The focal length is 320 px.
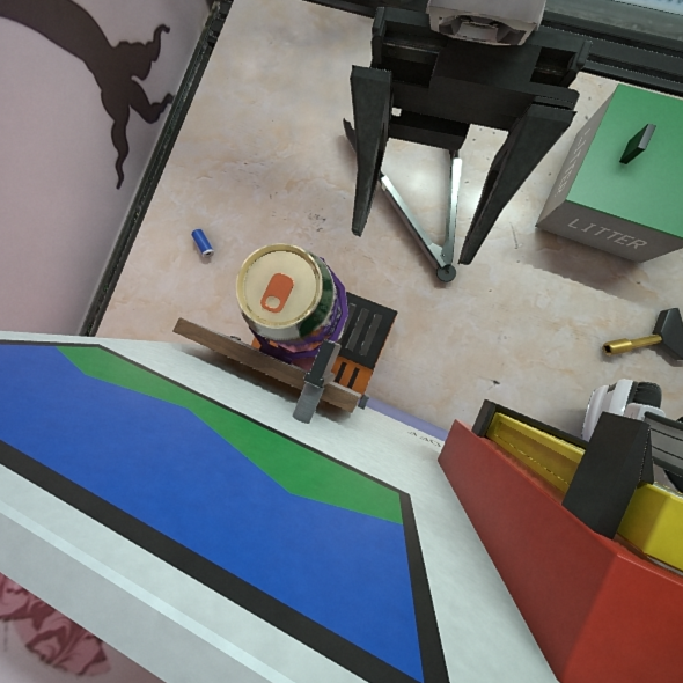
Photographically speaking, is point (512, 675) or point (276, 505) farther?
point (276, 505)

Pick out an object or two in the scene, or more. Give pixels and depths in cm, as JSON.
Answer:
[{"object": "key", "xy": [677, 338], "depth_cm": 39.0}, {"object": "grating", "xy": [388, 316], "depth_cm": 36.7}, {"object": "bin", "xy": [610, 205], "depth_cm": 34.7}, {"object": "drink container", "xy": [310, 313], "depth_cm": 19.5}]

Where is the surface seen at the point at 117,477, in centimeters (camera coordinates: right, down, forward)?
(-5.8, 3.5, 8.1)

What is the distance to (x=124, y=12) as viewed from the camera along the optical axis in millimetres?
428

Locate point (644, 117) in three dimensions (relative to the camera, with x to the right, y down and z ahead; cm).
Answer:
(31.1, -23.0, 34.7)

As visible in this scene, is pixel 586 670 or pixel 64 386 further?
pixel 64 386

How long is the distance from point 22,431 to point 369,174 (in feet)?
0.612

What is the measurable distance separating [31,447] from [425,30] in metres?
0.232

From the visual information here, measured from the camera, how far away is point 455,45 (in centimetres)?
16.0

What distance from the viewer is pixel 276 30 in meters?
0.484

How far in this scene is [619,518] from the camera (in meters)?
0.087

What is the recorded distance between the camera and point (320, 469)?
13.9 cm

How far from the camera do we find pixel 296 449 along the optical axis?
0.491 feet

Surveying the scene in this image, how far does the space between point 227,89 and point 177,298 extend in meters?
0.326

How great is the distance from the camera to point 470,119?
0.651 ft

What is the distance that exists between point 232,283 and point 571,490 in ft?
1.500

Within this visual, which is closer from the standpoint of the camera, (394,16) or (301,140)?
(394,16)

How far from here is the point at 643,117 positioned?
34.8 cm
